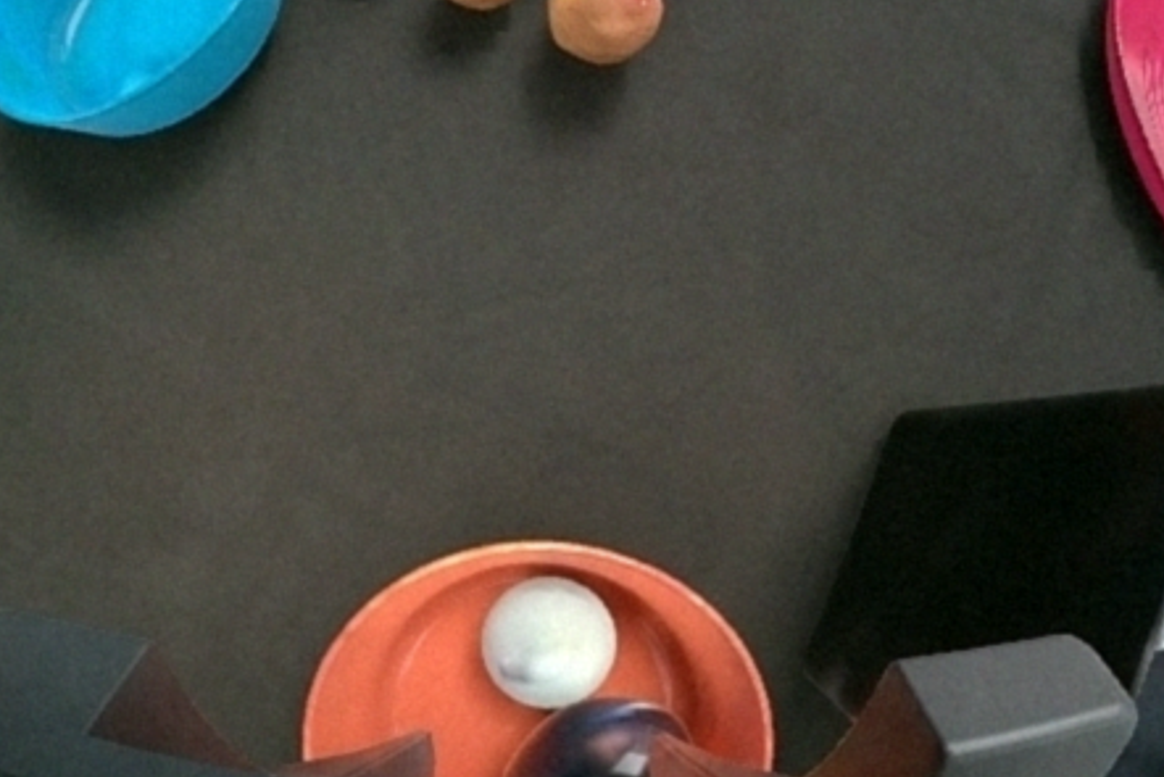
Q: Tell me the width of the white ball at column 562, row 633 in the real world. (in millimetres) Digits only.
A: 34
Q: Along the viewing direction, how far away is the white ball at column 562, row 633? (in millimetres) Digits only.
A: 170
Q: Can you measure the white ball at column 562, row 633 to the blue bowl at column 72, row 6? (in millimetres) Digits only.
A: 275
